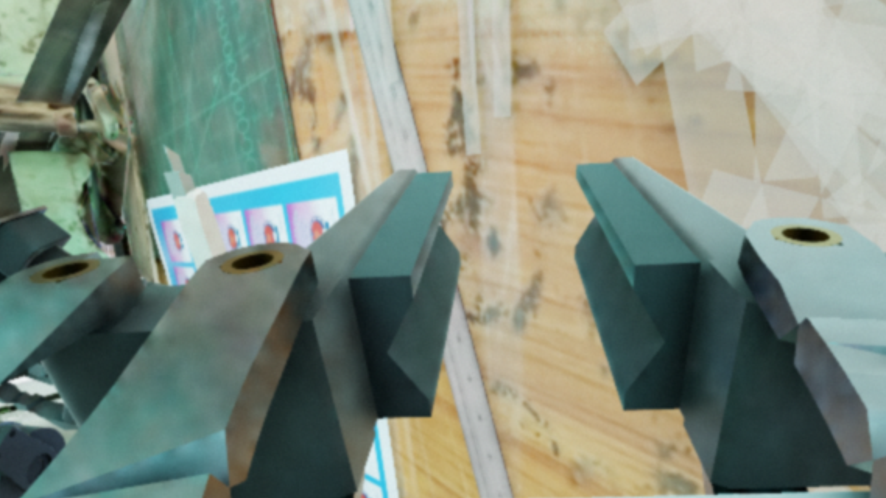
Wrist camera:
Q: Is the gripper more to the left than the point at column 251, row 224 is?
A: no
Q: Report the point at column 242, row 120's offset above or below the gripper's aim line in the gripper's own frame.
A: The TCP, moving up or down in the gripper frame to center on the point at column 242, row 120, needs to go 2.7 cm down.
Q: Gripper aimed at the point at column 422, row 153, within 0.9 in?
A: no
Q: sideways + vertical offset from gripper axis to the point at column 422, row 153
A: Shift 5.0 cm to the left and 2.4 cm down.
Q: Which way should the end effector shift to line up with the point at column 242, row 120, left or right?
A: Left!
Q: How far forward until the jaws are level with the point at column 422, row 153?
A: Approx. 19.3 cm.
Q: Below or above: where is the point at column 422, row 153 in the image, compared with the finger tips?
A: In the image, the point at column 422, row 153 is above the finger tips.
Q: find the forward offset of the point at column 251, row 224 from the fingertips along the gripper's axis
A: 33.4 cm.
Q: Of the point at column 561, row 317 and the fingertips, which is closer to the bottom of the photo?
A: The point at column 561, row 317 is nearer the bottom of the photo than the fingertips.
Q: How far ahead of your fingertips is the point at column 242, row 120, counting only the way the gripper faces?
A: That'd be 34.8 cm.
